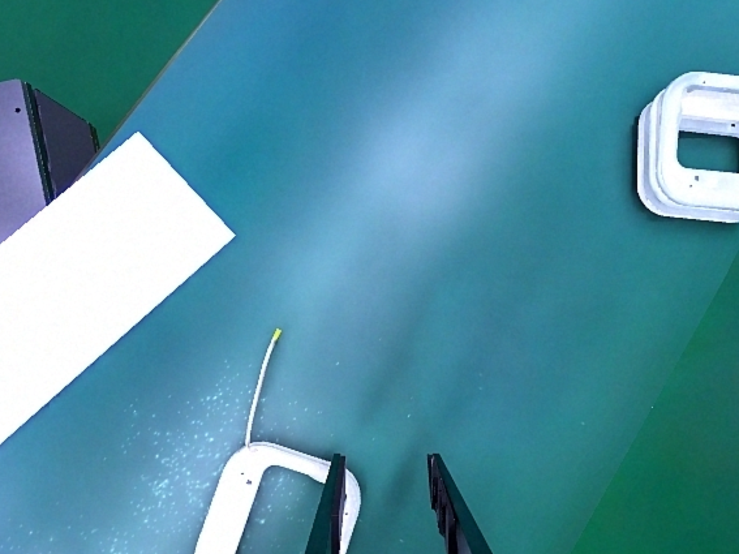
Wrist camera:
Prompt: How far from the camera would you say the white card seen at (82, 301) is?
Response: 21.3 centimeters

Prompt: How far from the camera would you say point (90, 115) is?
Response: 98.5 centimeters

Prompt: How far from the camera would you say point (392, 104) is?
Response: 23.5 centimeters

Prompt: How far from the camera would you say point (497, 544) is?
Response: 22.4 centimeters

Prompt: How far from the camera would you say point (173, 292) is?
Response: 21.9 centimeters

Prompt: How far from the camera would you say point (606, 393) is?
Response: 23.3 centimeters

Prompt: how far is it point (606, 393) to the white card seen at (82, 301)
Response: 36.7 centimeters

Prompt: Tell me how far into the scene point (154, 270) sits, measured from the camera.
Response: 21.7 centimeters

